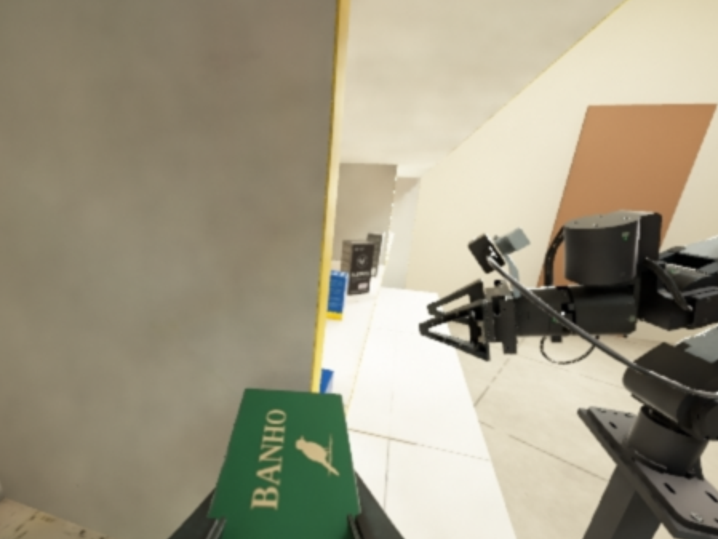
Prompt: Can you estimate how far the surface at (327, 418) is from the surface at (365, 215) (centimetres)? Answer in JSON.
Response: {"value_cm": 91.7}

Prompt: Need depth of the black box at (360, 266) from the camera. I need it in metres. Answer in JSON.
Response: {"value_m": 0.685}

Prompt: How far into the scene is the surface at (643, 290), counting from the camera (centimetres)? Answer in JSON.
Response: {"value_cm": 38.7}

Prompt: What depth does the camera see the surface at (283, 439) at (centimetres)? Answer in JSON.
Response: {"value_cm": 7.8}

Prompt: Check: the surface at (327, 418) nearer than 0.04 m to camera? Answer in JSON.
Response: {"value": false}

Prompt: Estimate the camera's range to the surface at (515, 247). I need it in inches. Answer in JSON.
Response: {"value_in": 15.1}

